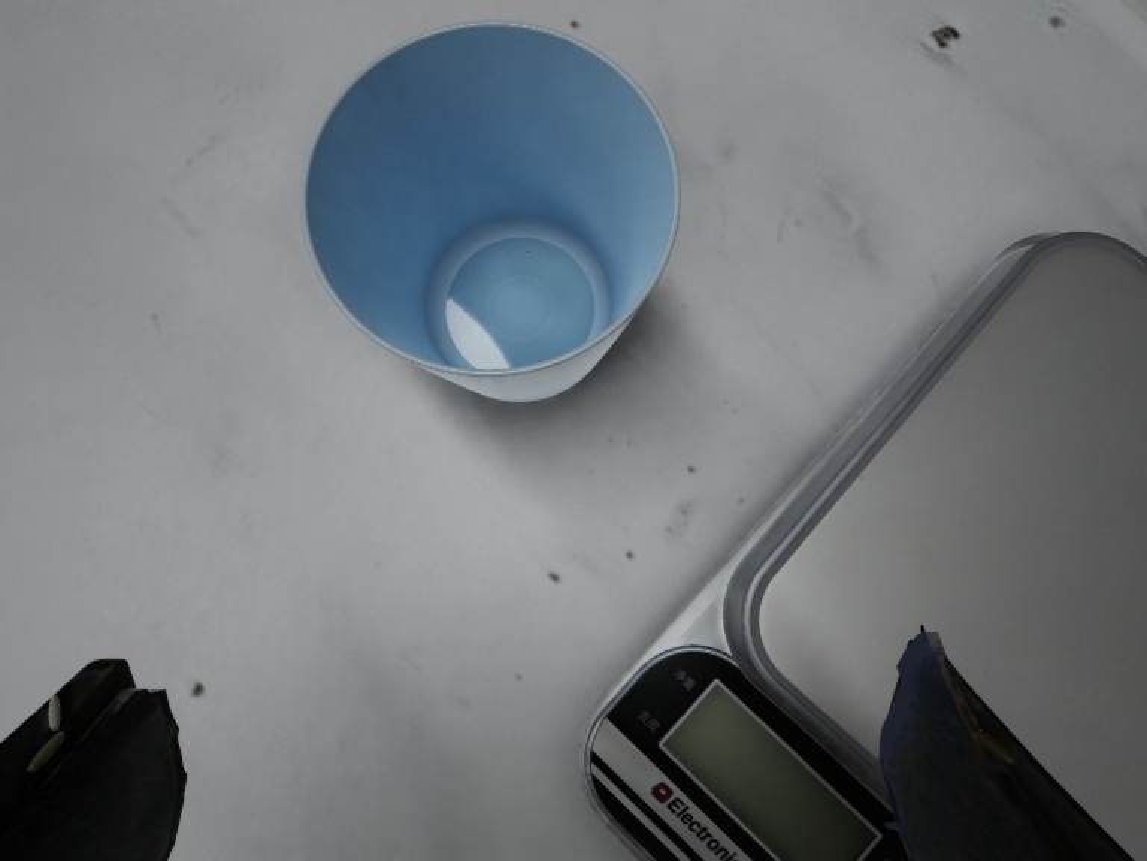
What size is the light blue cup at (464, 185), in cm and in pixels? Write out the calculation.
Actual size ≈ 7.7 cm
Endpoints: (323, 115), (656, 282)
Apparent size = sqrt((656 - 323)^2 + (282 - 115)^2) = 373 px
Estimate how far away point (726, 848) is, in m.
0.193
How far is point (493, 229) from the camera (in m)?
0.235
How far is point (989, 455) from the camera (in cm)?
19.1
